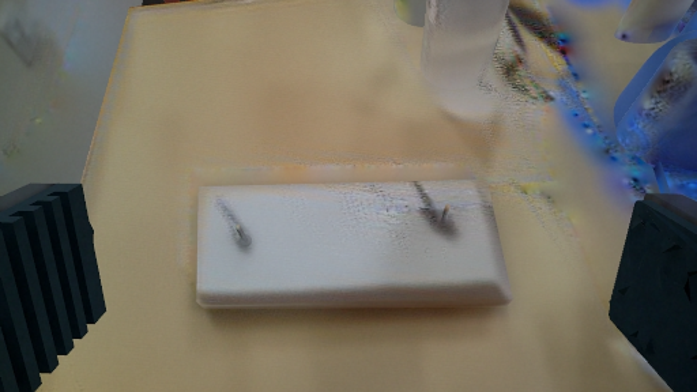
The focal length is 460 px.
Query: What's the distance from my viewpoint to the white board at 410,238?
Result: 32.7 centimetres
Query: I need to know which is nearer the camera, pixel 682,59 or pixel 87,302.
Result: pixel 87,302
Query: How far do you reckon the white board at 410,238 is from pixel 29,383?
Result: 27.9 centimetres
Query: What's the camera depth reading for pixel 29,383?
Result: 6.3 centimetres
Query: Next, the distance between pixel 87,302 and pixel 507,281.
Result: 27.7 centimetres
Query: What depth does the camera see pixel 331,242 at?
Result: 33.0 centimetres
